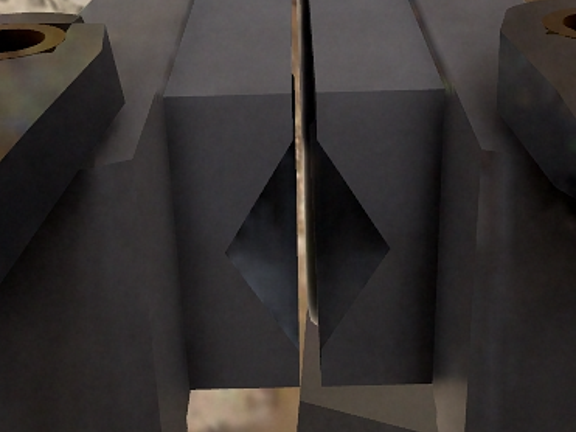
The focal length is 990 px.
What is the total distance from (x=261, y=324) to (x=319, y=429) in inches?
20.42

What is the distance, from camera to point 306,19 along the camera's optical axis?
0.317 feet

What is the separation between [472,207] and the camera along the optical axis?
4.9 cm

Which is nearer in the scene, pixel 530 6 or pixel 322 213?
pixel 530 6

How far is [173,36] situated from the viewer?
6.6 centimetres

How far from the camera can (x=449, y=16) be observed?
2.67 inches

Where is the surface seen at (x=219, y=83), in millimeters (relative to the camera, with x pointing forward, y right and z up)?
(60, -4, 8)

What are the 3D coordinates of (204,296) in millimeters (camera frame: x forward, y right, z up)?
(64, -5, -5)

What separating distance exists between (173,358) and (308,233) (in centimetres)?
4.9

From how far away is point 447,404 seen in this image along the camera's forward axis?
0.060 metres

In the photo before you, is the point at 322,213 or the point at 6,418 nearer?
the point at 6,418

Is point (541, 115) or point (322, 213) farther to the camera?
point (322, 213)

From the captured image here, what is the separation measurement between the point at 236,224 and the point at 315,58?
0.47 inches

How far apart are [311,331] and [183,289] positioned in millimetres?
1086

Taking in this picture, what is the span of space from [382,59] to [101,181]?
0.077 ft

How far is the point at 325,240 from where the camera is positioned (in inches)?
3.03

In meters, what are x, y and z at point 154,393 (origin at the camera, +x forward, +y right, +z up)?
(0.053, -0.007, -0.009)

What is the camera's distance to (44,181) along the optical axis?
0.130 ft

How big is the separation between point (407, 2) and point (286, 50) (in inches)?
0.56

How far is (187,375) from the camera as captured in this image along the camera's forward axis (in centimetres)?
6.6

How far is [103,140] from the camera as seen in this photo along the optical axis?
0.161 ft
